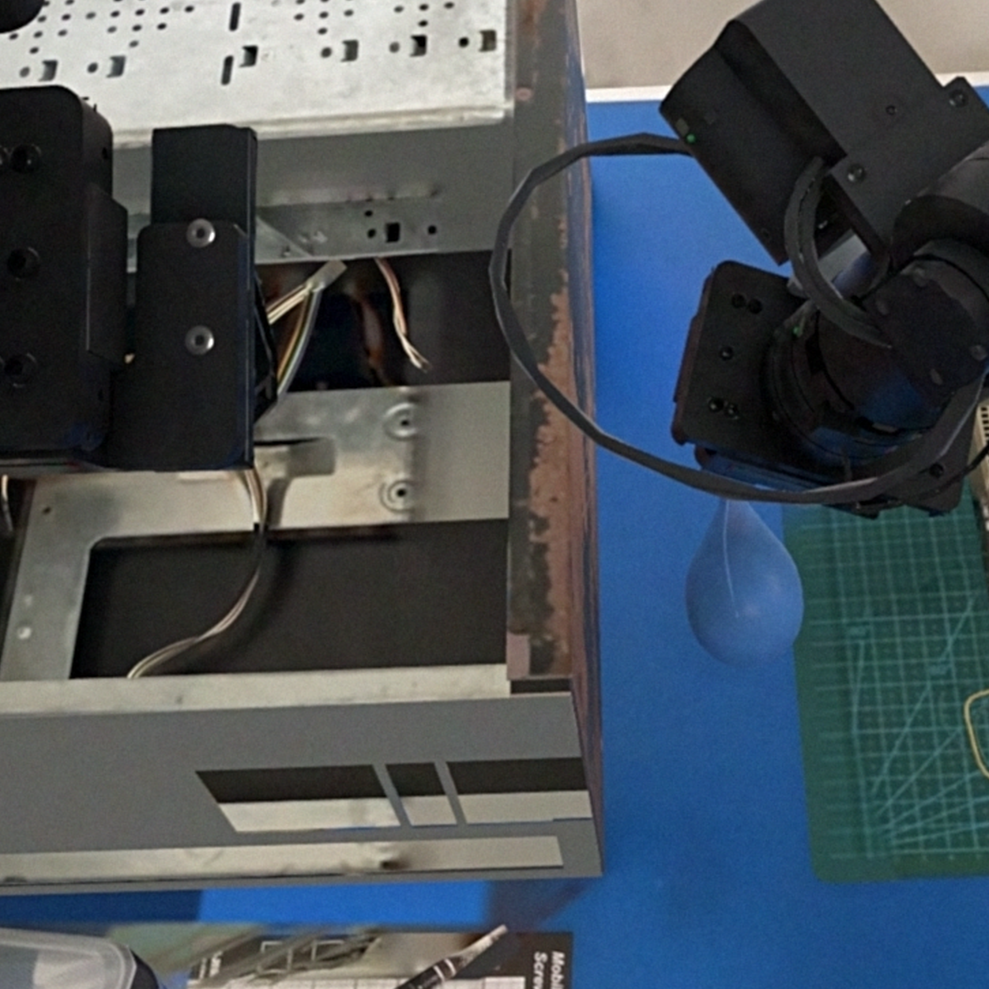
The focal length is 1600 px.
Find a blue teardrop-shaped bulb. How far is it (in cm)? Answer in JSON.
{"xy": [743, 605], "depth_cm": 60.1}
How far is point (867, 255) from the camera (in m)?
0.459
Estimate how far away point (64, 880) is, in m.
0.615
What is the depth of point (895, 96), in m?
0.428
